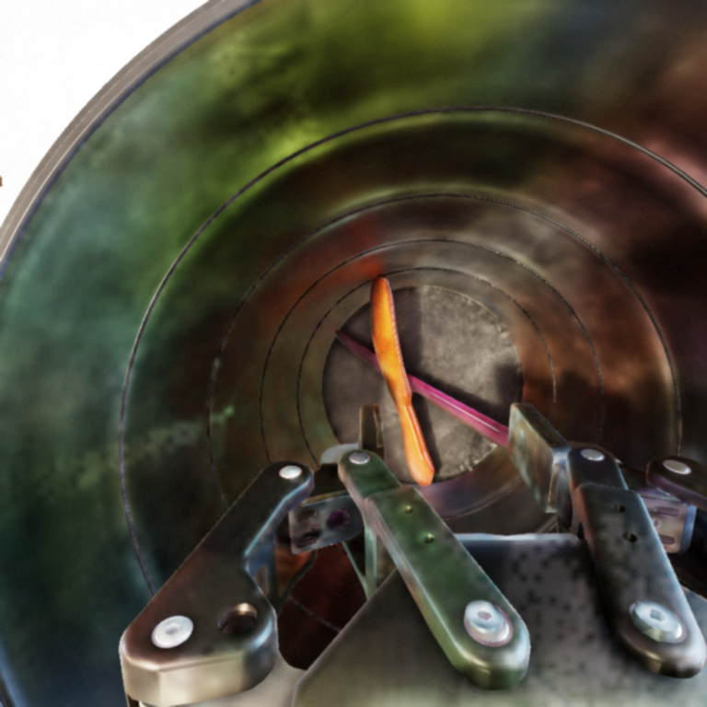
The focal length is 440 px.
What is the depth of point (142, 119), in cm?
10.8
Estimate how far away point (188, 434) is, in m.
0.204
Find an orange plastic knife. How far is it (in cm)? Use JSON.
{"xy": [383, 306], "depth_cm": 31.6}
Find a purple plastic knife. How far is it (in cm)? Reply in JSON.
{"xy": [464, 415], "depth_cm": 31.8}
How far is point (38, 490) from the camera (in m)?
0.134
